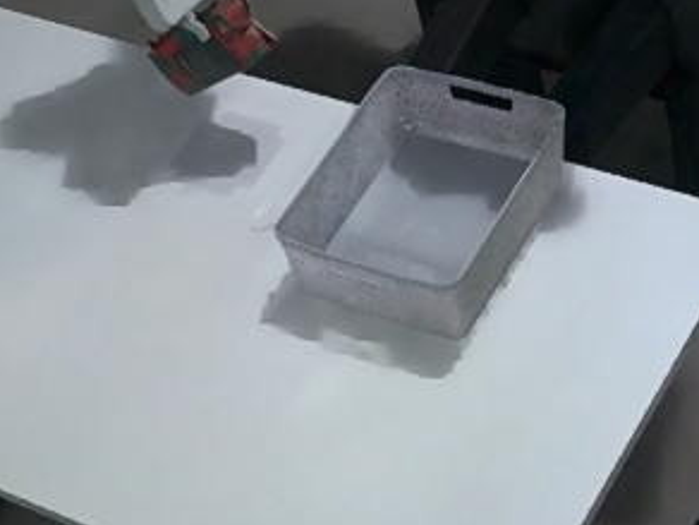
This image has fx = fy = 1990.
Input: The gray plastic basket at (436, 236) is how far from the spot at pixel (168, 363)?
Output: Approximately 0.40 meters.
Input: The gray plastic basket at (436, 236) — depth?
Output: Approximately 2.72 meters.
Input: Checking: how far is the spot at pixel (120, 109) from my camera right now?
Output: Approximately 3.04 meters.
